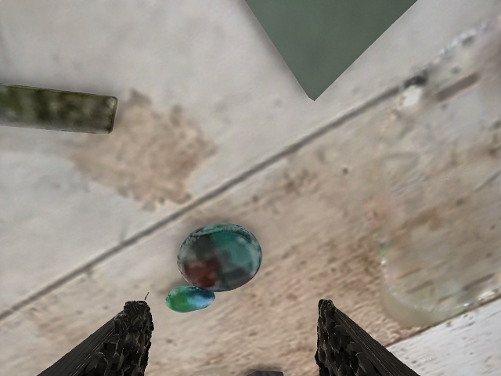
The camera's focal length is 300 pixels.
<question>I'm about to grab the dark multicolour oval stone @ <218, 251>. How wide is it? (Unit: centimeters)</question>
<answer>Around 3.1cm.</answer>
<question>Can you measure the dark multicolour oval stone @ <218, 251> to the small green blue stone @ <185, 297>? (Unit: centimeters)</question>
<answer>Around 2.5cm.</answer>
<question>Please tell me whether the green rectangular stone @ <16, 112> or the dark multicolour oval stone @ <218, 251> is farther from the camera.</question>
<answer>The dark multicolour oval stone.</answer>
<question>The length of the small green blue stone @ <185, 297> is what? (Unit: centimeters)</question>
<answer>Around 1.9cm.</answer>
